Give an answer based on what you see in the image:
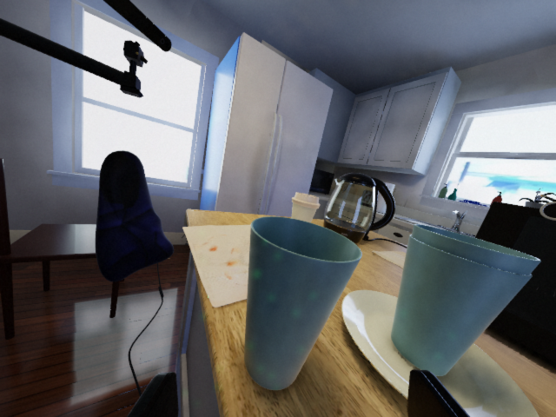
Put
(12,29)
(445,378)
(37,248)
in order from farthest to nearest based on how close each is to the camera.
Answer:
(37,248) → (12,29) → (445,378)

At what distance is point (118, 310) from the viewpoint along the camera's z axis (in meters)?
1.146

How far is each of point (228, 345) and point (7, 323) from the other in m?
1.484

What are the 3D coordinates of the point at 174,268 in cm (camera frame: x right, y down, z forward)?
(-97.4, 56.6, 166.7)

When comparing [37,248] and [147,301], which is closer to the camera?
[37,248]

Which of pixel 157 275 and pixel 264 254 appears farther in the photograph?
pixel 157 275

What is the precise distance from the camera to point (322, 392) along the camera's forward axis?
0.151 m

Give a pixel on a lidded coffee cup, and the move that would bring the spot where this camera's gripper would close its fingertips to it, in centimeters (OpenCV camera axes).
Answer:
(307, 201), offset (8.4, -8.8, 45.0)

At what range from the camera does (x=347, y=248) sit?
15.3 cm

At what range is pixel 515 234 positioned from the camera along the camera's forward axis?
270 mm

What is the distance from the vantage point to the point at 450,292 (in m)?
0.158

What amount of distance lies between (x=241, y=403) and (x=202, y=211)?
498 mm

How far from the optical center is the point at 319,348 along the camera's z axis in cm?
18.9

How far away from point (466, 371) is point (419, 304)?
0.108 m

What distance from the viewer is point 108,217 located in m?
0.792

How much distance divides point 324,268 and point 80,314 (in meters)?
1.668

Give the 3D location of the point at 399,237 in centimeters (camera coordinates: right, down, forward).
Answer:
(103.1, 24.7, 151.2)

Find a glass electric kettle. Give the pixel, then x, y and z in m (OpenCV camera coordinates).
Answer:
[360, 202], at (0.257, -0.018, 0.551)

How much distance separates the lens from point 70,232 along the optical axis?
1.066m
